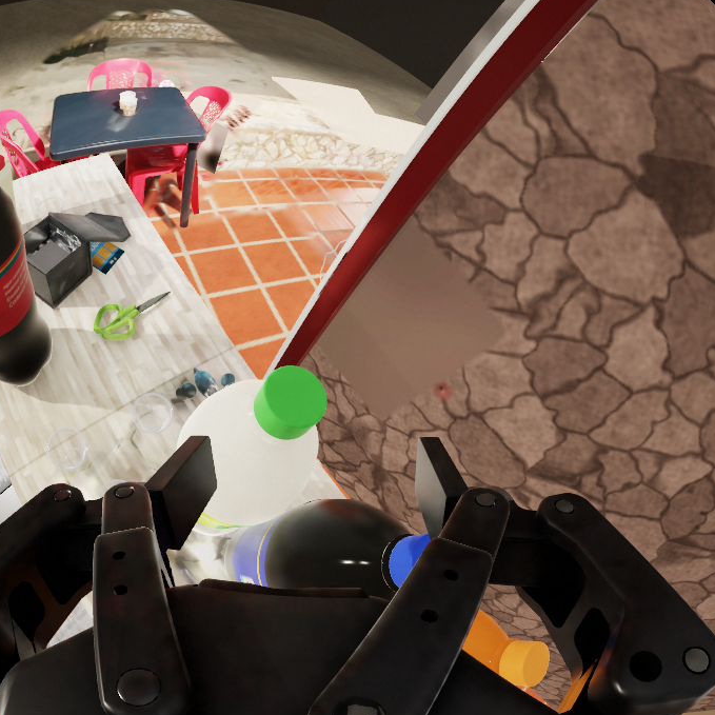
Camera-to-clear plastic cup at pixel (74,449) range? [cm] 33.7 centimetres
Tell me whether the spot at (423,494) is closer to the camera than the black box at pixel (54,290). Yes
What's the depth of the dark cola bottle at pixel (12,346) in this frame? [cm] 26.4 centimetres
Would you say the spot at (130,523) or the green handled scissors at pixel (123,313) is farther from the camera? The green handled scissors at pixel (123,313)
how far away is the clear plastic cup at pixel (74,449) from the black box at pixel (54,290)
[cm] 23.0 centimetres
